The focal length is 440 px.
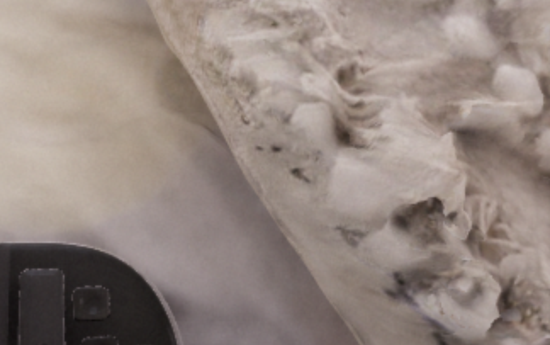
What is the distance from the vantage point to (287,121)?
0.13m

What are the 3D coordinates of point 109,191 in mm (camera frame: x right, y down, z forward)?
(-77, 8, 186)

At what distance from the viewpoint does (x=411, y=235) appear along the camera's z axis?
0.390 feet

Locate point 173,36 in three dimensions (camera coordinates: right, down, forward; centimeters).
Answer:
(-4.3, -5.2, 17.6)

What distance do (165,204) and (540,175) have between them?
0.411 feet

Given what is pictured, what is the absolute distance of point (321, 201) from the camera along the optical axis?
0.418 feet

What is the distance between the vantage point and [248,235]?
0.19 m

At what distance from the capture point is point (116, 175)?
0.627ft

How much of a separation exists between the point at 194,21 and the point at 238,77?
0.03 meters

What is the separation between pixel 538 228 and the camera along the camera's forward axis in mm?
127

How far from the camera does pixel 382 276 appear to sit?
0.12 m

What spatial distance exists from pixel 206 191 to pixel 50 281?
9.2cm

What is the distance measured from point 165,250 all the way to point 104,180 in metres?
0.04

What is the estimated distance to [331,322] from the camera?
189 millimetres

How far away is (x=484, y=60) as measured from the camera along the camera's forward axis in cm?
13.4

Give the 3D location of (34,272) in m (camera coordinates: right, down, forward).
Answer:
(-0.072, 0.029, 0.113)
